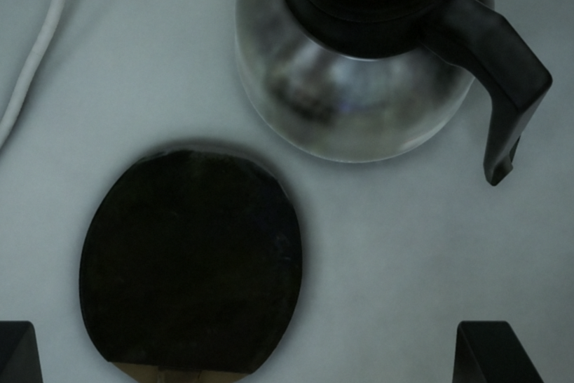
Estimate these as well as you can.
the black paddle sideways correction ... left by 0.049 meters
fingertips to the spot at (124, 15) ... 0.439 meters
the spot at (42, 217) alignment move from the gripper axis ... left by 0.160 meters, down by 0.133 meters
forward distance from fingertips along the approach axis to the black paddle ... 0.307 meters
